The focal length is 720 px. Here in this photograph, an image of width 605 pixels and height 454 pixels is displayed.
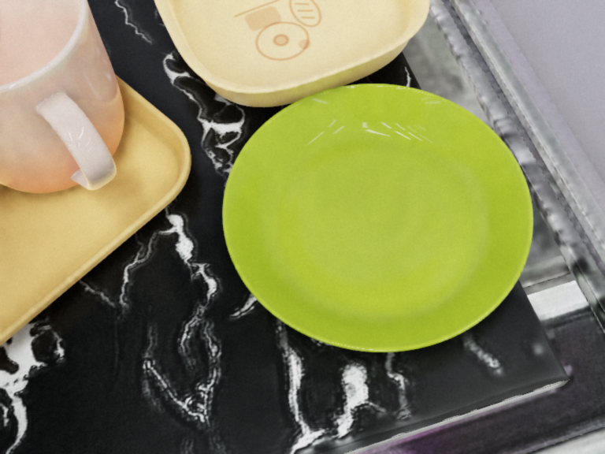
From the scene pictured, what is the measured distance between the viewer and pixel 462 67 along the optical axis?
458 millimetres

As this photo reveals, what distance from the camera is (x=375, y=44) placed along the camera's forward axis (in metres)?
0.42

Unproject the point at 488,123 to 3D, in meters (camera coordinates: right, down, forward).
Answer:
(0.113, -0.063, 0.440)

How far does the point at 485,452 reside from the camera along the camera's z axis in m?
0.33

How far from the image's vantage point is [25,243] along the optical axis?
37.1 cm

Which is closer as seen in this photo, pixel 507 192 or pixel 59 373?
pixel 59 373

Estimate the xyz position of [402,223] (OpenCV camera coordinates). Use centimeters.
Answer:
(5.1, -0.2, 36.8)

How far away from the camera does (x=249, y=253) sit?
35.3cm

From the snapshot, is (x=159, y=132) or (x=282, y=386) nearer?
(x=282, y=386)

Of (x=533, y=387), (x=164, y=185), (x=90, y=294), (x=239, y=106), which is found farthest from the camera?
(x=239, y=106)

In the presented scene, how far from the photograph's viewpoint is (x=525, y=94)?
0.44m

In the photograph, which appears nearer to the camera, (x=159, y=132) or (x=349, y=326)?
(x=349, y=326)

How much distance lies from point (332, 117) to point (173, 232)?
10.6cm

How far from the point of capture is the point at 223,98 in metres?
0.42

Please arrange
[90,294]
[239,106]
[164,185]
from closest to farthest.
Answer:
[90,294]
[164,185]
[239,106]

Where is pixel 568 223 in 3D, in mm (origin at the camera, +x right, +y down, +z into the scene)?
(146, -2, 397)

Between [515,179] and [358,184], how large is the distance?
0.08 m

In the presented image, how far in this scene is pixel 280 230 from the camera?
36.9 cm

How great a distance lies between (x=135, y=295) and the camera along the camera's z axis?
0.36 m

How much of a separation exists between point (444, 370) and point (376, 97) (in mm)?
151

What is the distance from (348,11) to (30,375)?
0.27 metres

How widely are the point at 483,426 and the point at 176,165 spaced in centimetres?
20.4

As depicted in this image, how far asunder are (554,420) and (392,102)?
7.12 inches
